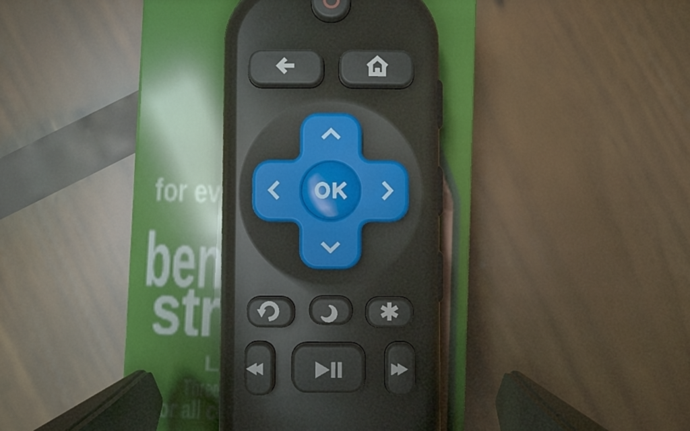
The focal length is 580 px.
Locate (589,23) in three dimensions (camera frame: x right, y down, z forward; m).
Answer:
(0.080, -0.063, 0.190)

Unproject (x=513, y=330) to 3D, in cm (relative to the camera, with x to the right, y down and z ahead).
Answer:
(5.4, 3.6, 18.5)

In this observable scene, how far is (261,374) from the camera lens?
105mm

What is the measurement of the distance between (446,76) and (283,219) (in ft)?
0.169

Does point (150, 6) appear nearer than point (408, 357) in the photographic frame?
No

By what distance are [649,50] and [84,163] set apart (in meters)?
0.187

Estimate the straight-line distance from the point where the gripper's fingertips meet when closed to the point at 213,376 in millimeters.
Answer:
27

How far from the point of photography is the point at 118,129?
18.8 centimetres

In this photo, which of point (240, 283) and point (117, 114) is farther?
point (117, 114)

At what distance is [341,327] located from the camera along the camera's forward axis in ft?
0.352

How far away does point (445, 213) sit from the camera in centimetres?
12.8

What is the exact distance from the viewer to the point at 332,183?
0.108 meters

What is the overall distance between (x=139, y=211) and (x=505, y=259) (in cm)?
11.4

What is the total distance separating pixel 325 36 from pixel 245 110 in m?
0.020

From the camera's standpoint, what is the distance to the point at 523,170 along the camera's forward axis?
7.40 inches

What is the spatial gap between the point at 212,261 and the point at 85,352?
0.086 metres

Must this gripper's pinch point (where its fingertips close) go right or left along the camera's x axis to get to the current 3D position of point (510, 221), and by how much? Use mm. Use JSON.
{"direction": "right", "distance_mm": 56}

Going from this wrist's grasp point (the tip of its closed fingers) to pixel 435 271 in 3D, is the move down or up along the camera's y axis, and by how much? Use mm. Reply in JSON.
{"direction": "up", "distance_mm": 23}

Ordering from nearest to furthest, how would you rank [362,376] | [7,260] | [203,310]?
[362,376] < [203,310] < [7,260]

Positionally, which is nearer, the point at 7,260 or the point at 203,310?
the point at 203,310

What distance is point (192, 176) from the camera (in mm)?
128

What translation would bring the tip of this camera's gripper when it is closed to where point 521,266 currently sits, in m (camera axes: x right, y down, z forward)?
(0.060, -0.017, 0.071)

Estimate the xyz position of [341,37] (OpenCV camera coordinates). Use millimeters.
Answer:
(-1, -34, 110)

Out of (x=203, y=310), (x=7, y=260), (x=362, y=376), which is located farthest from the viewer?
(x=7, y=260)

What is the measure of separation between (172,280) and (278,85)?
49mm

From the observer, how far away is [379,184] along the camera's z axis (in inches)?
4.24

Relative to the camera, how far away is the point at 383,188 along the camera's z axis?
108 mm
